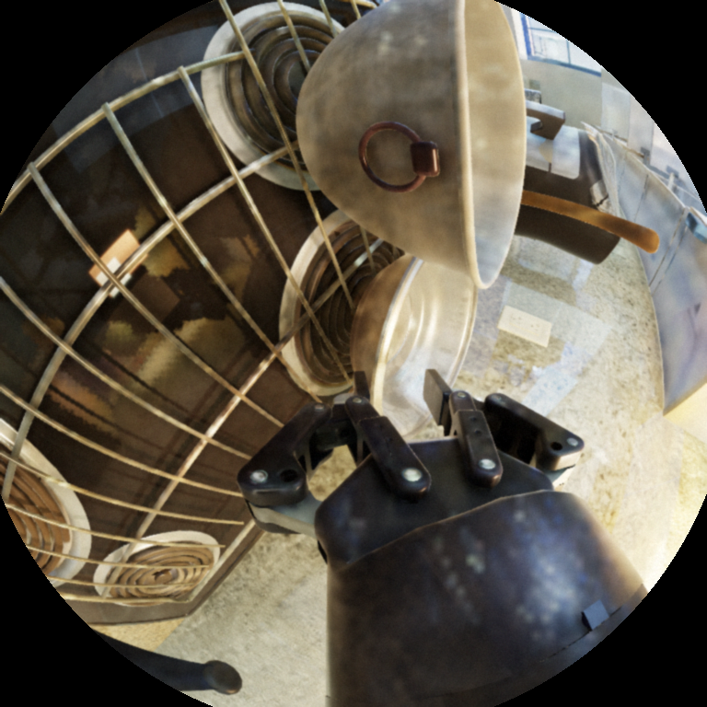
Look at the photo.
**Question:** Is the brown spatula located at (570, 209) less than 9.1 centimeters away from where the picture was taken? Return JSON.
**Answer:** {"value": false}

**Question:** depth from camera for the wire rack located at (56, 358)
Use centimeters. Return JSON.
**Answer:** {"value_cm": 6.9}

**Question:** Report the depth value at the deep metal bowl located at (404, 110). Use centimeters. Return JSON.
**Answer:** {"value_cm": 5.7}

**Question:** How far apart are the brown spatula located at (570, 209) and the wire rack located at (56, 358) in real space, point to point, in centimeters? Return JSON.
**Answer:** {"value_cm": 42.2}

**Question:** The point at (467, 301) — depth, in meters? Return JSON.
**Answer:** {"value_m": 0.329}

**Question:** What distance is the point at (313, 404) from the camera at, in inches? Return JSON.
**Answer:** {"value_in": 4.7}

